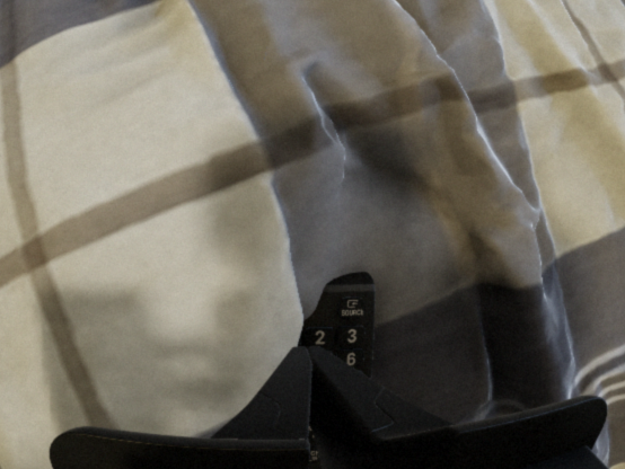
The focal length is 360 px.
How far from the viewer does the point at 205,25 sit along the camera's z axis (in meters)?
0.104

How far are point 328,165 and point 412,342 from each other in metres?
0.079

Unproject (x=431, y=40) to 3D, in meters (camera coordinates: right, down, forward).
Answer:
(0.048, -0.076, 0.124)

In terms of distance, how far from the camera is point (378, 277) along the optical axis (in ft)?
0.454

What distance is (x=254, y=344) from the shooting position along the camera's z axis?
0.110m

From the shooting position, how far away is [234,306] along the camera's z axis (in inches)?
4.12

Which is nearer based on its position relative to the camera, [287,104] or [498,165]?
[287,104]

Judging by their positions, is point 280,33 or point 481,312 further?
point 481,312

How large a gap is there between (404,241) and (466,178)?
0.114ft

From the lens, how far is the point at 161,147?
0.099 meters

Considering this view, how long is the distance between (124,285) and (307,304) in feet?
0.199

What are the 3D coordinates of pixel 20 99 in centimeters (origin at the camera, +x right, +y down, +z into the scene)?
(-10.3, -5.2, 9.6)

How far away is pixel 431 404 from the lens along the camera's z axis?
134 mm

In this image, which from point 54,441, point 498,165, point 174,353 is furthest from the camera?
point 498,165

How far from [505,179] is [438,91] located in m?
0.043

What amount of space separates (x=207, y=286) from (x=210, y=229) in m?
0.017

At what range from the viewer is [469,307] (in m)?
0.135

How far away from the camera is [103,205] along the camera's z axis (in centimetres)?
9.4

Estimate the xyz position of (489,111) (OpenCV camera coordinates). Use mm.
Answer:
(78, -54, 141)

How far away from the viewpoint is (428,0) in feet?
0.412

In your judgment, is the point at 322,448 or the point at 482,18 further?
the point at 482,18

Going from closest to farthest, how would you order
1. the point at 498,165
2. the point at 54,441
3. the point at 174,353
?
the point at 54,441
the point at 174,353
the point at 498,165

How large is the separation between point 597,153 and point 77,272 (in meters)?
0.225
